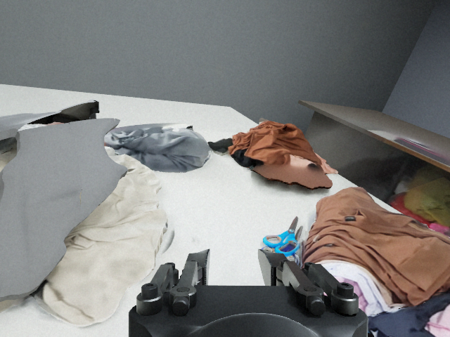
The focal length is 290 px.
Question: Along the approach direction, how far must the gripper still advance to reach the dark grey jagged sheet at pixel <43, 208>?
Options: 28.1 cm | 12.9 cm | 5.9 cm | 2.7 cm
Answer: 12.9 cm

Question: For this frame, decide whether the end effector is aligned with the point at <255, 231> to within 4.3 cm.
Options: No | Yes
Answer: No

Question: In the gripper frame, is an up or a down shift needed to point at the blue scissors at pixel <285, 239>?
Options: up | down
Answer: down

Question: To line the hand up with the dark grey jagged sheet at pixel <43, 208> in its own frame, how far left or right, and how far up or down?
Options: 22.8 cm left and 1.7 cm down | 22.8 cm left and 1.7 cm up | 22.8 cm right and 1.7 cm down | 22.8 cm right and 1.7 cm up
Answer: 22.8 cm left and 1.7 cm up

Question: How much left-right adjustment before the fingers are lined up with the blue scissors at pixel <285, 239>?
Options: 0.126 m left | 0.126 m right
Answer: 0.126 m right

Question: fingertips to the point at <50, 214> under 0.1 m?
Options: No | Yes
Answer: No

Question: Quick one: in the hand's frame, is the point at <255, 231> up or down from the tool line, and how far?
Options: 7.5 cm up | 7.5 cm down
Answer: 7.5 cm down

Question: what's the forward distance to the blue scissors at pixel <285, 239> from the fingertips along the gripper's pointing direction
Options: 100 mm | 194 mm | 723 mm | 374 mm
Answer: 374 mm

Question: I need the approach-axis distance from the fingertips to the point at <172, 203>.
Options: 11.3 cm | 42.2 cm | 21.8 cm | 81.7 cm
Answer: 42.2 cm

